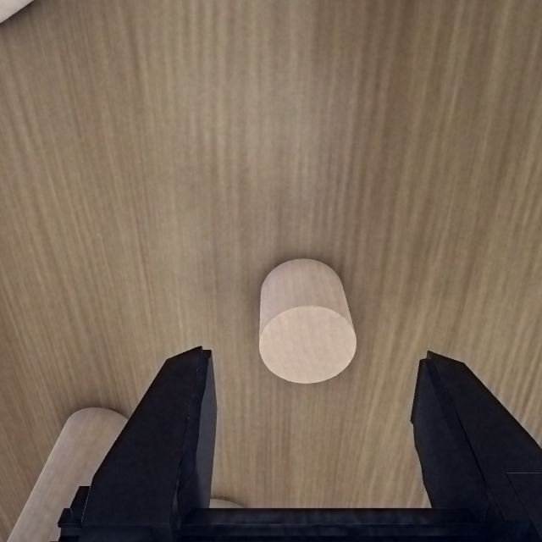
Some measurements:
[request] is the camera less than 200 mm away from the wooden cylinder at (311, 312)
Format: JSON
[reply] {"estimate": true}
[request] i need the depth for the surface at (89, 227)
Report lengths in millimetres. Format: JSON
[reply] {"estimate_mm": 153}
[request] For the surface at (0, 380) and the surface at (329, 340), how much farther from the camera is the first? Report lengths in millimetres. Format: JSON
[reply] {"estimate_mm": 47}
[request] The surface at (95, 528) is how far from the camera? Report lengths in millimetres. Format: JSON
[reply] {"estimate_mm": 75}
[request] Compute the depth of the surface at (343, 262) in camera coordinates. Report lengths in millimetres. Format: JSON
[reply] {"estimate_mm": 160}
